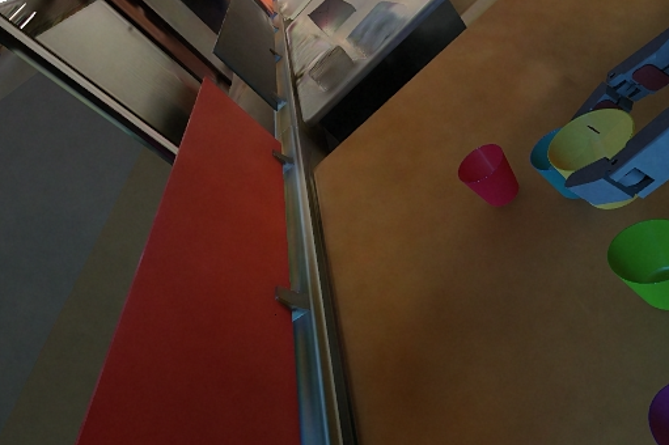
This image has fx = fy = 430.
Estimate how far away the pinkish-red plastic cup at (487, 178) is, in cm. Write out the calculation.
True size ≈ 10.2 cm
Endpoints: (473, 150), (501, 205)
Size in the image = √((501 - 473)² + (205 - 150)²) = 62 px
Depth = focal length · true size / size in the image = 430 · 10.2 / 62 = 70.7 cm
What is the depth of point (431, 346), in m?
0.67
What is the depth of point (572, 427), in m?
0.48
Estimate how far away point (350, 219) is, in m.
1.04
